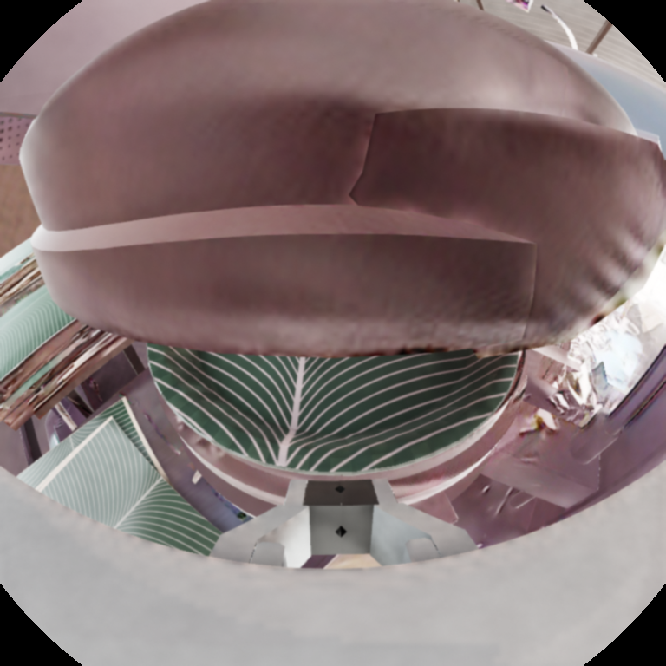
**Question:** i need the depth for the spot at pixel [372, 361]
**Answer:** About 194 mm

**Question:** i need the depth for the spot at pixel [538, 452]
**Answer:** About 195 mm

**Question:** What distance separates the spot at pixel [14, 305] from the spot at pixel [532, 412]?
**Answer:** About 1036 mm

